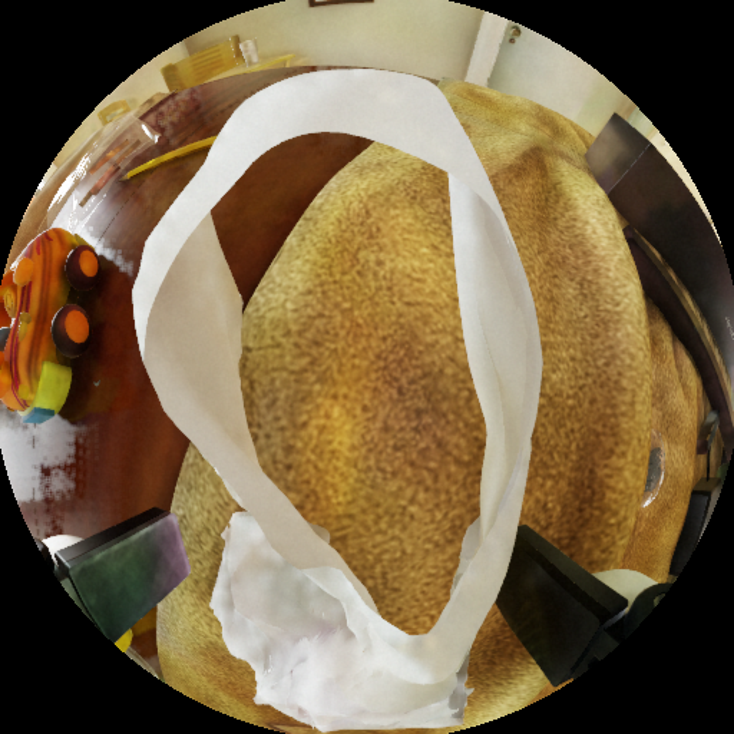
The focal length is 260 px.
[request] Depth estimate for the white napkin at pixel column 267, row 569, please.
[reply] Roughly 4.8 cm.
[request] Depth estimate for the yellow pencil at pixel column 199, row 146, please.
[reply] Roughly 11.2 cm.
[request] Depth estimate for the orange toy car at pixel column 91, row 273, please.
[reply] Roughly 8.2 cm.
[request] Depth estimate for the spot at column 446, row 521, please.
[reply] Roughly 7.1 cm.
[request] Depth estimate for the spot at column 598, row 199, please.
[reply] Roughly 8.2 cm.
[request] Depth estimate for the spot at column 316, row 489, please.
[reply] Roughly 7.1 cm.
